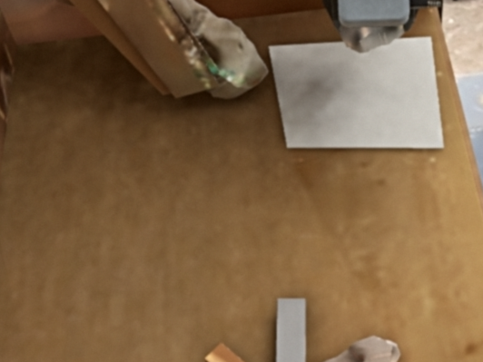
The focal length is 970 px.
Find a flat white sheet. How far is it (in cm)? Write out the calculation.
Location: (383, 92)
Edges: (278, 101), (437, 92)
Span in pixels = √((437 - 278)² + (101 - 92)²) = 159 px
True span ≈ 13.5 cm
Distance = focal length × true span / span in pixels = 970 × 13.5 / 159 = 82.4 cm
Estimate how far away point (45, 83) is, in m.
0.863
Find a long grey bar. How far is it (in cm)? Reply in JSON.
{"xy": [290, 308], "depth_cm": 68.8}
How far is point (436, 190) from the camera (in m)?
0.766
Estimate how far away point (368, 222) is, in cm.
75.0
